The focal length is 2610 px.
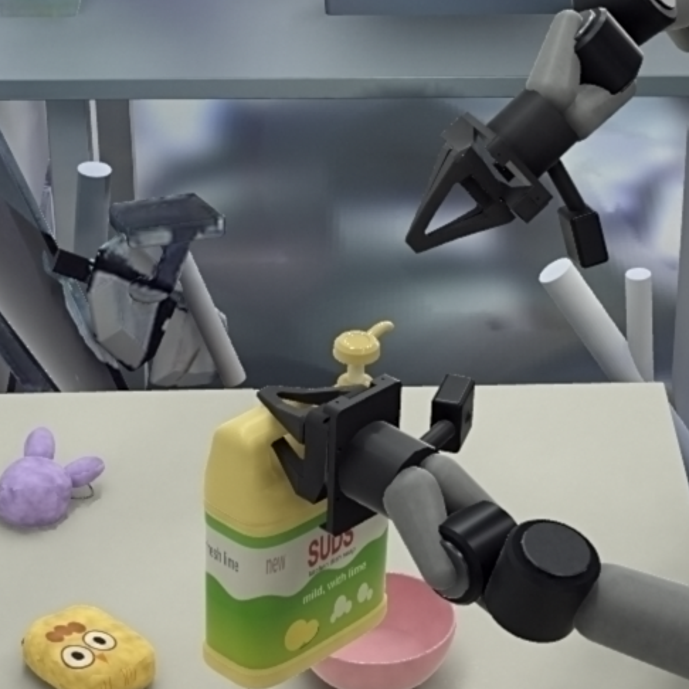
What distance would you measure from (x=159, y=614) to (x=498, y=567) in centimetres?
58.6

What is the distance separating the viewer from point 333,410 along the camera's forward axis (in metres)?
1.738

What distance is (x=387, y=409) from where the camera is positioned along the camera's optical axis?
177.5 cm

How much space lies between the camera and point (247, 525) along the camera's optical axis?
181.0cm

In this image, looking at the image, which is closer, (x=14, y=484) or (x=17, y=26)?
(x=14, y=484)

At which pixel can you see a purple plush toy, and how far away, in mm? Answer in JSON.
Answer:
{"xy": [26, 492], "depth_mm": 2308}

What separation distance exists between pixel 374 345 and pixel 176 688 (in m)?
0.413

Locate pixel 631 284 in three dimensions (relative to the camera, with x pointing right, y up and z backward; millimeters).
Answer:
(316, 66, -2877)

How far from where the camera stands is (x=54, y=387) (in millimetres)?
2568

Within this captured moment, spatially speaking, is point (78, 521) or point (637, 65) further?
point (78, 521)

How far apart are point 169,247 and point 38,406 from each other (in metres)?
0.449

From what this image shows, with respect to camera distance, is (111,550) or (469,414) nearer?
(469,414)

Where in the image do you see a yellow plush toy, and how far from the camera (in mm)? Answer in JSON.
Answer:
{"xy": [73, 655], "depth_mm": 2088}

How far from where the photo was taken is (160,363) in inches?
119.71

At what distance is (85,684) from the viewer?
2.073m

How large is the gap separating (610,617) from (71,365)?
4.217ft

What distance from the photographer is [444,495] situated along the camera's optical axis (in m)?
1.737

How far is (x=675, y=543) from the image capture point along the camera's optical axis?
2294mm

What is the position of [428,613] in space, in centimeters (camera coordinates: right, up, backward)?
(7.0, -22.3, -215.8)
